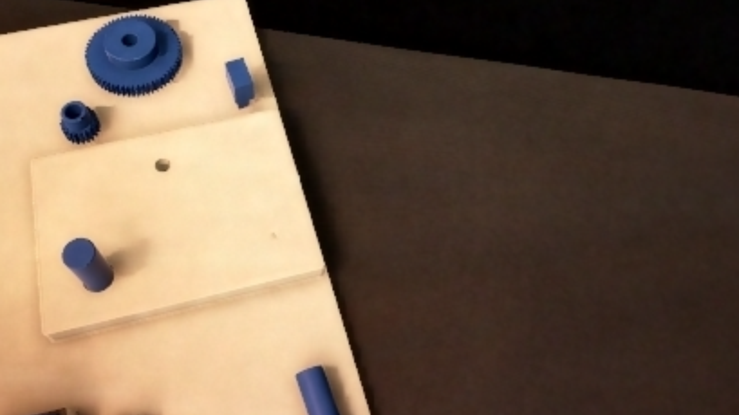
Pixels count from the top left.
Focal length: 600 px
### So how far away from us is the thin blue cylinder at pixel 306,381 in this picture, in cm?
Depth: 29.6 cm.

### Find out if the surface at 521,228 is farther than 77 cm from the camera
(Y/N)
N.

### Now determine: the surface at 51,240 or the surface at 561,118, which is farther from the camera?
The surface at 561,118.

